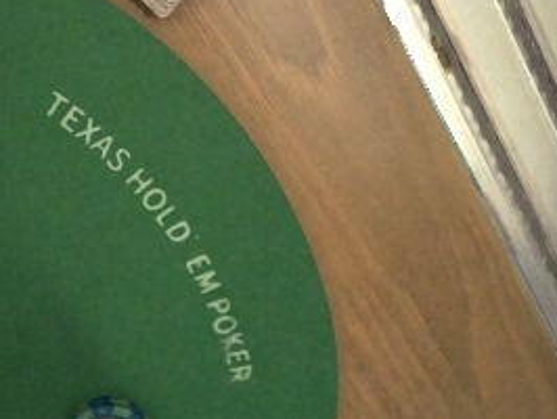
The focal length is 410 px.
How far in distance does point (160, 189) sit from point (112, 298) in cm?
5.7

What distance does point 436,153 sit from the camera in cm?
21.4

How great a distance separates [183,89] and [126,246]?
0.074 meters

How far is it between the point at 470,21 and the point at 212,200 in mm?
129

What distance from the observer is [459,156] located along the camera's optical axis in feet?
0.721

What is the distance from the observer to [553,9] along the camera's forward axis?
208 mm

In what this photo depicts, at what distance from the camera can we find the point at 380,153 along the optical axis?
20.5 centimetres

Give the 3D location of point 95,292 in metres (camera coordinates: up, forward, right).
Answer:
(-0.038, 0.179, -0.085)

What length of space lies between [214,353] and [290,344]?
36mm

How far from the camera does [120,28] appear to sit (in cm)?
14.3

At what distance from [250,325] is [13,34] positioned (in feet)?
0.554

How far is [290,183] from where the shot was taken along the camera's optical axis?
195mm

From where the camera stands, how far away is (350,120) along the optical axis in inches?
7.65

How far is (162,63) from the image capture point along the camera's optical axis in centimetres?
15.4

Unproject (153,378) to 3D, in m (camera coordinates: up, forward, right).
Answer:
(-0.081, 0.205, -0.065)

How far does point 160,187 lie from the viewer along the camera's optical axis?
172 millimetres

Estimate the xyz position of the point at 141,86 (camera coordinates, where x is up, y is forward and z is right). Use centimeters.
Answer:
(5.0, 15.4, -5.6)
